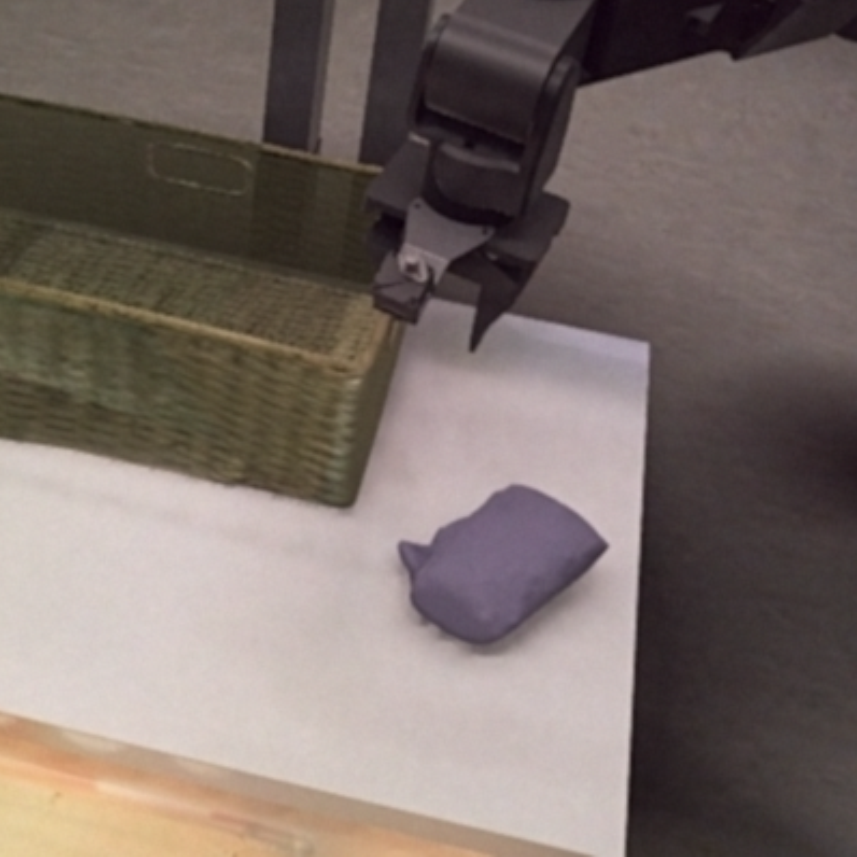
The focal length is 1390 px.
(1) how long is the purple folded cloth actually, not in the image
Solution: It's 4.6in long.
(2) I'd like to know the width of the purple folded cloth.
Solution: Around 2.9in across.
